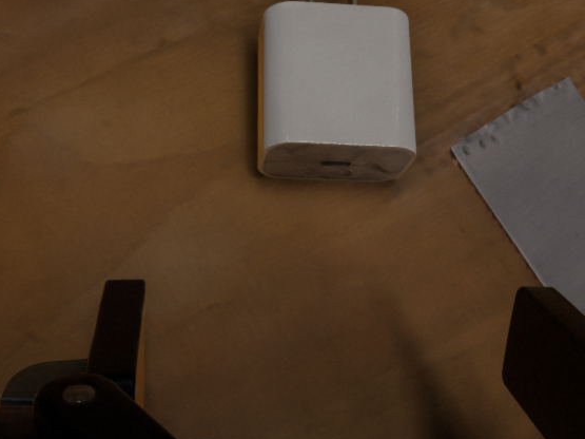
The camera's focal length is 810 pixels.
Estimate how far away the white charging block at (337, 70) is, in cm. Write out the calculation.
True size ≈ 4.9 cm
Endpoints: (336, 180), (338, 3)
Size in the image = √((338 - 336)² + (180 - 3)²) = 177 px
Distance = focal length × true size / size in the image = 810 × 4.9 / 177 = 22.4 cm
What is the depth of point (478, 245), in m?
0.234
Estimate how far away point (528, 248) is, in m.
0.233
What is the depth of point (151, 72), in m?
0.239
